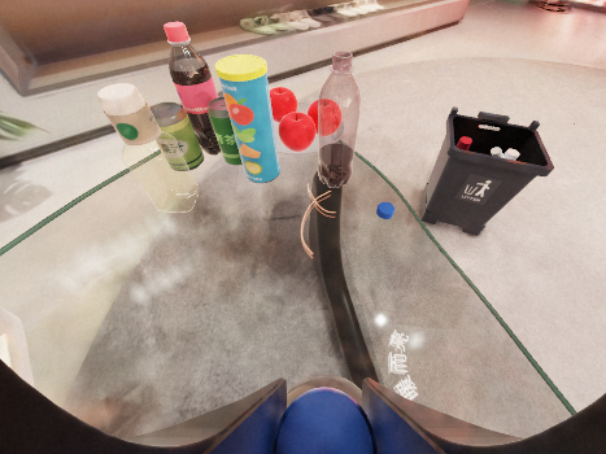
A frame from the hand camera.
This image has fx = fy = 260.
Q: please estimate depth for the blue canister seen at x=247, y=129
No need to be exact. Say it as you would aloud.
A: forty-one centimetres
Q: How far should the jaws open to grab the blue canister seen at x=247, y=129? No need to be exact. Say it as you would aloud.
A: six centimetres
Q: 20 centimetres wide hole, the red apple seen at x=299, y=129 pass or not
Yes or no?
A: yes
